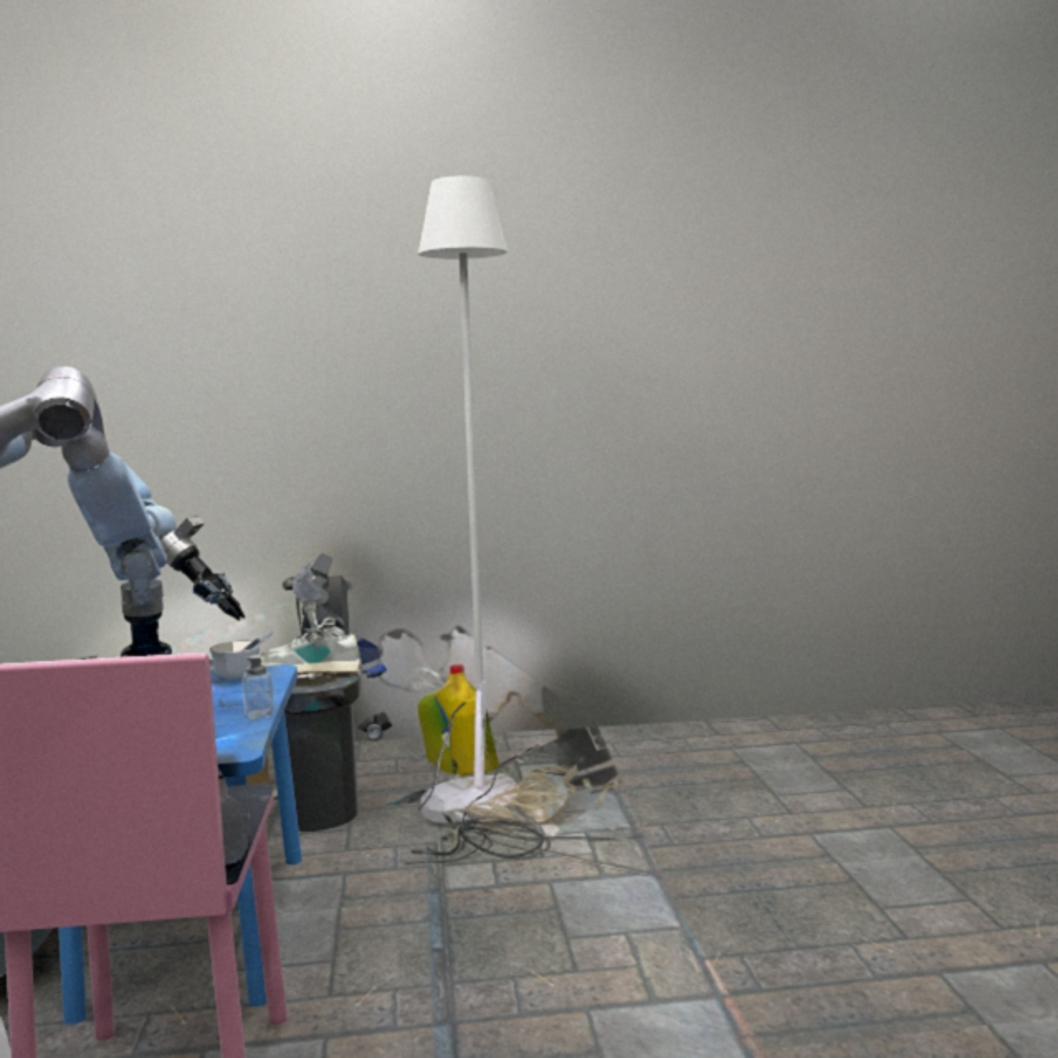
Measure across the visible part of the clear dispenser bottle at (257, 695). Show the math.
Physical span ≈ 8.1 cm
Endpoints: (257, 676), (257, 717)
Span in pixels = 717 - 676 = 41 px
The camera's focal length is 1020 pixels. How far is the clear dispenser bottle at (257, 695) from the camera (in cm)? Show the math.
Distance from the camera = focal length · physical span / span in pixels = 1020 · 8.1 / 41 = 201.5 cm
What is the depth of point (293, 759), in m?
2.572
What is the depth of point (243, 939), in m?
1.848
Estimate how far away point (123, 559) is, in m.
1.899
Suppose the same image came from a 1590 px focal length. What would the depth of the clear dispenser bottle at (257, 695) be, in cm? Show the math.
Distance from the camera = focal length · physical span / span in pixels = 1590 · 8.1 / 41 = 314.1 cm
